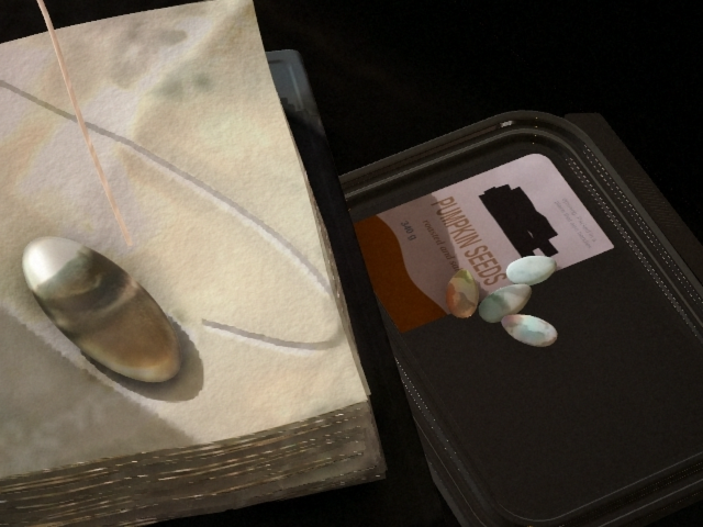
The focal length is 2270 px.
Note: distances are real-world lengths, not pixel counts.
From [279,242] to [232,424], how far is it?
67mm

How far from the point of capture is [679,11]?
3.011 ft

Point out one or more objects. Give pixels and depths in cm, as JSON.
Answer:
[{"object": "seed", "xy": [534, 333], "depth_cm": 80.8}]

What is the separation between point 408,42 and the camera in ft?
2.954

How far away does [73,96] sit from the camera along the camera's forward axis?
27.44 inches

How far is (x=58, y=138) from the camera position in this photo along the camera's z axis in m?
0.751

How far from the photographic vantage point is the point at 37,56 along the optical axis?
768 millimetres

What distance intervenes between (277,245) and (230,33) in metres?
0.089

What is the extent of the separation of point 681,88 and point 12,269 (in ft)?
0.985

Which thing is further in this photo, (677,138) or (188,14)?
(677,138)

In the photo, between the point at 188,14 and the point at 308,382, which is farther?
the point at 188,14

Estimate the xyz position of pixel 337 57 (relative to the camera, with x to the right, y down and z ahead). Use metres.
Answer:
(-0.005, -0.081, 0.894)

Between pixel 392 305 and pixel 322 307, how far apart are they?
0.105m

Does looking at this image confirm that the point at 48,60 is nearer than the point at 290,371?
No

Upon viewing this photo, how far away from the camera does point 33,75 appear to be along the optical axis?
76.4 cm

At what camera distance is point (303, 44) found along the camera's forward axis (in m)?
0.897

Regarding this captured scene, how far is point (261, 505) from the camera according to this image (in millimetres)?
724

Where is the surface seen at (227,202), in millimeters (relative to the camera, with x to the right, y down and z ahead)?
(-40, -20, 737)
